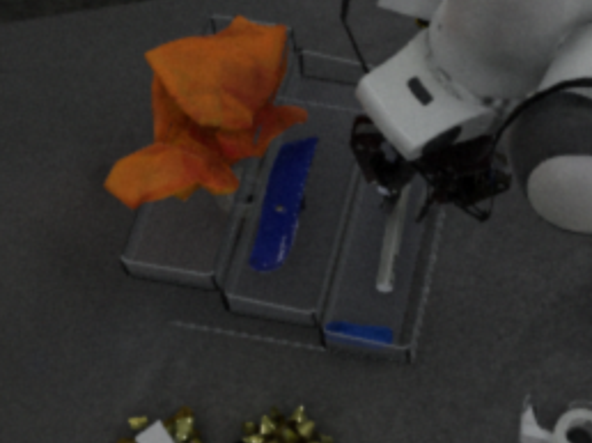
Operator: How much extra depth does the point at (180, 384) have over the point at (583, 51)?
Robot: That's about 26.5 centimetres.
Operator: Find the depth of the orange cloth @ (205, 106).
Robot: 91.7 centimetres.
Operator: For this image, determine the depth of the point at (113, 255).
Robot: Around 99.8 centimetres.
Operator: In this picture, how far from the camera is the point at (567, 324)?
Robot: Estimated at 92.2 centimetres.
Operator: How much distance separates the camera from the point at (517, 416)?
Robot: 88.3 centimetres from the camera.
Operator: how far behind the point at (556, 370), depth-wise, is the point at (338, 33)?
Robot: I'd say 21.4 centimetres.
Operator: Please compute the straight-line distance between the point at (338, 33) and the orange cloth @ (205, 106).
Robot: Close to 24.7 centimetres.
